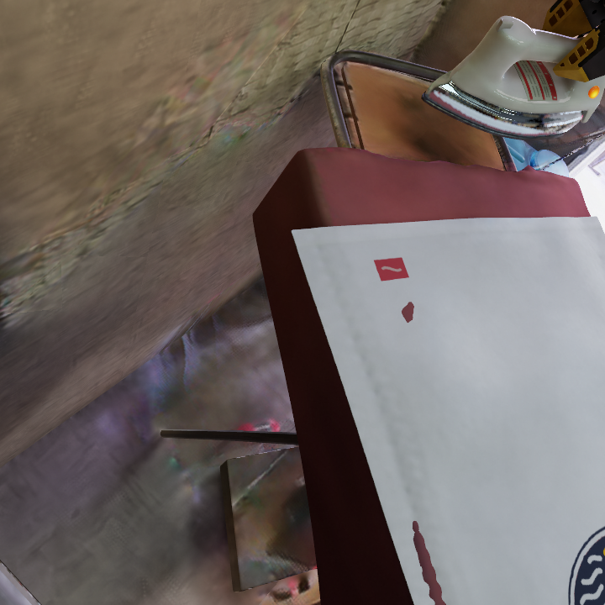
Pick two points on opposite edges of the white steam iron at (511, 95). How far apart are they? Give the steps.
Real size ≈ 12.7 cm
Opposite edges: (500, 136), (531, 27)
Size in pixels = √((531 − 500)² + (136 − 27)²) = 113 px
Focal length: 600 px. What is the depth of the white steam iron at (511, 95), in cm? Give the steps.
Depth = focal length × real size ÷ size in pixels = 600 × 12.7 ÷ 113 = 67.4 cm
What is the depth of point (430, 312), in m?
0.641
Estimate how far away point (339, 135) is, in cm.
73.8
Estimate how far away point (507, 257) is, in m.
0.741
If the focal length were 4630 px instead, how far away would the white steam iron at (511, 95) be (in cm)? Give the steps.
Depth = focal length × real size ÷ size in pixels = 4630 × 12.7 ÷ 113 = 520.4 cm
